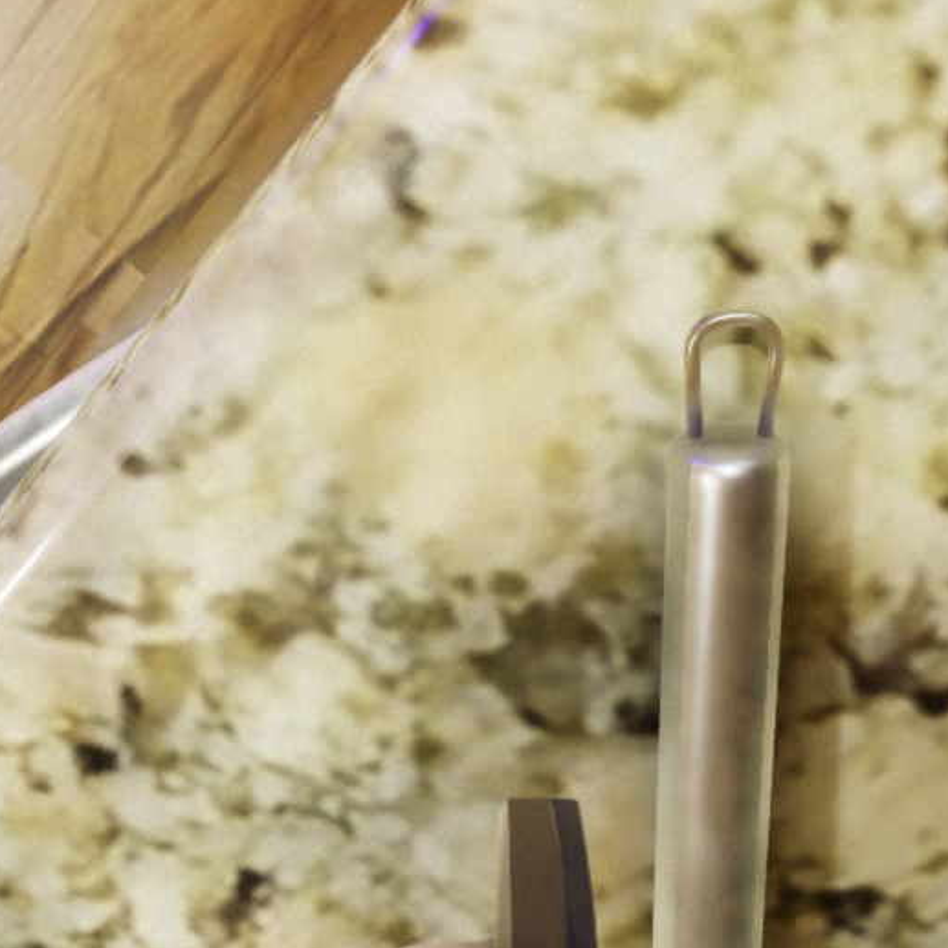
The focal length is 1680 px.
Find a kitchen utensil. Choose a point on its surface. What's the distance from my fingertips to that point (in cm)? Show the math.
Where the fingertips would meet: pixel (791, 878), depth ≈ 16.4 cm
Kitchen utensil: pixel (701, 750), depth ≈ 25.9 cm
Forward = object depth − fingertip depth = 25.9 − 16.4 = 9.5 cm
Right of the fingertips ≈ 0.7 cm
Down from the fingertips ≈ 0.1 cm
Total distance = √(forward² + right² + down²) = √(9.5² + 0.7² + 0.1²) = 9.5 cm
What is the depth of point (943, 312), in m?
0.250
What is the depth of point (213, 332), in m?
0.256
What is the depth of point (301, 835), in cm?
29.0
